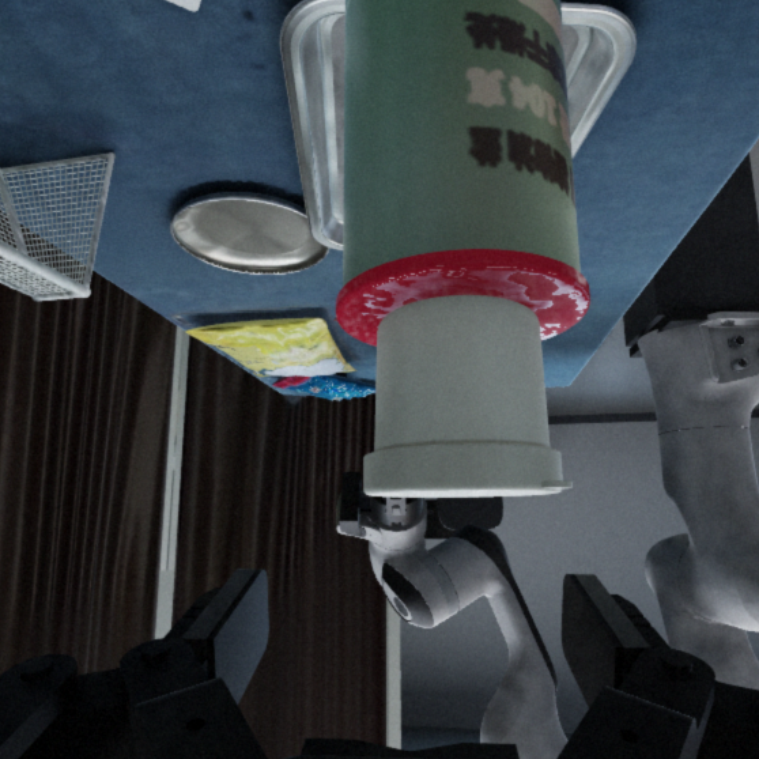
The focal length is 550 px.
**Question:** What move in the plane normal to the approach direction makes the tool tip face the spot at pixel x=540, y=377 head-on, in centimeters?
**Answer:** right by 3.3; up by 5.9

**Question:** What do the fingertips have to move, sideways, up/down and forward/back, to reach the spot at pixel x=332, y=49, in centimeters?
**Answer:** left by 4.7; up by 22.8; forward by 18.8

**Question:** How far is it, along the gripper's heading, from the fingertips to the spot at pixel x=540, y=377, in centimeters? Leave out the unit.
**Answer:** 0.5

